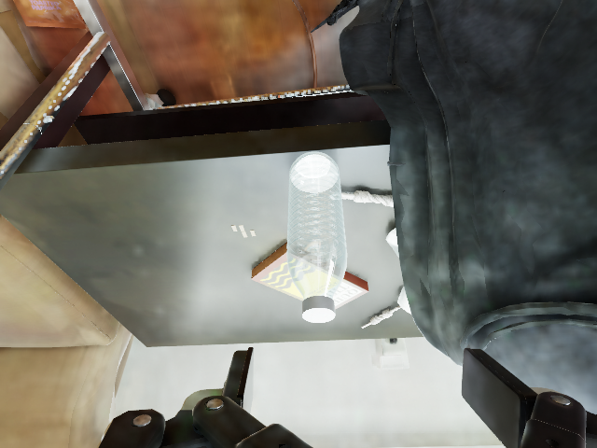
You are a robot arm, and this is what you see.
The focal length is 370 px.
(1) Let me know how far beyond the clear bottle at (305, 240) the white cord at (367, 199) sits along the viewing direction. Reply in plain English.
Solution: The white cord at (367, 199) is 5.2 inches farther back.
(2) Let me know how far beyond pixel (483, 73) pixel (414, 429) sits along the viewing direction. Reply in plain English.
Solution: Pixel (414, 429) is 26.0 inches farther back.
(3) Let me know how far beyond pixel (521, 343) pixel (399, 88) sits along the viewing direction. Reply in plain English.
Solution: Pixel (399, 88) is 7.4 inches farther back.
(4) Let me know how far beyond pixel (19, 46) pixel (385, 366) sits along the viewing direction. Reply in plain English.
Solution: Pixel (385, 366) is 15.9 inches farther back.
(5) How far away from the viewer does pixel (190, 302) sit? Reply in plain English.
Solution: About 28.7 inches from the camera.
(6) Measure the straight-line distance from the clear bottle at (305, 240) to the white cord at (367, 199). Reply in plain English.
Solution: Roughly 6.5 inches.
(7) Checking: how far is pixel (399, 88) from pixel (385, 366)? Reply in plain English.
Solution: Roughly 37.1 inches.
